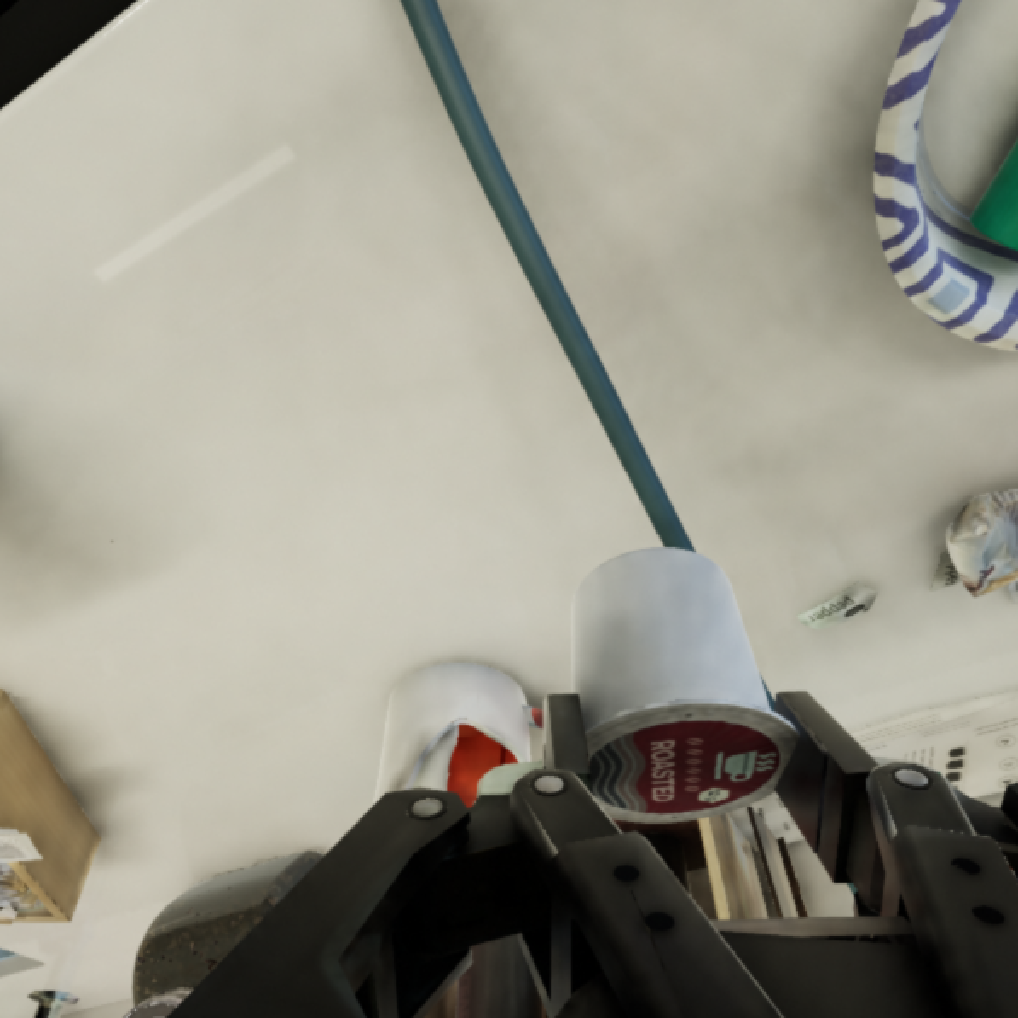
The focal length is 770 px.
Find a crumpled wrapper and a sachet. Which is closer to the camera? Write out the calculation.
Crumpled wrapper: at (1015, 526), depth ~ 34.1 cm
Sachet: at (853, 604), depth ~ 39.2 cm
Depths: 34.1 < 39.2
Answer: crumpled wrapper
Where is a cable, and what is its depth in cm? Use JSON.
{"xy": [422, 17], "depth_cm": 19.2}
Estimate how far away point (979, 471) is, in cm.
33.8
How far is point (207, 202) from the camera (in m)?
0.25
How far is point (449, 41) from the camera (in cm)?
19.5
